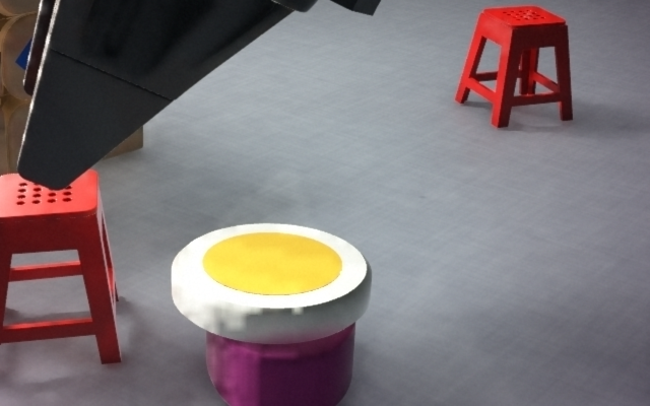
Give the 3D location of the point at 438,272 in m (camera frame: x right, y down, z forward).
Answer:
(0.034, 0.021, 0.361)

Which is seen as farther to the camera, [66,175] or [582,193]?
[582,193]

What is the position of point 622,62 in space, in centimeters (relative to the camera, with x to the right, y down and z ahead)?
(14.0, -6.6, 57.4)

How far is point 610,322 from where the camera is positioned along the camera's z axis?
1.109ft

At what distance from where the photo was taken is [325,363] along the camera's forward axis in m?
0.28

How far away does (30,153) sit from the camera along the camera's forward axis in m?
0.26

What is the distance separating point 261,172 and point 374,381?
0.457 feet

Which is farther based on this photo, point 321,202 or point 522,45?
point 522,45

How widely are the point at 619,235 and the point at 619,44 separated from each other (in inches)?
9.27

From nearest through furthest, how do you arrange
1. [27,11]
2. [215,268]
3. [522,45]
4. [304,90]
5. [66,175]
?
1. [66,175]
2. [215,268]
3. [27,11]
4. [522,45]
5. [304,90]

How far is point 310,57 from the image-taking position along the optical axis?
55.7cm

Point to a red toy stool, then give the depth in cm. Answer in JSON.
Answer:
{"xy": [500, 23], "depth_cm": 47.8}

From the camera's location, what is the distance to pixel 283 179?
1.385 feet

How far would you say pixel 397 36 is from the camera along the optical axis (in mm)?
598

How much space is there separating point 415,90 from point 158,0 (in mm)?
281

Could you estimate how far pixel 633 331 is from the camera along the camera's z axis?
0.33 metres

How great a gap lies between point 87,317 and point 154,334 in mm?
20

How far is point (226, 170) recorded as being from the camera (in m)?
0.43
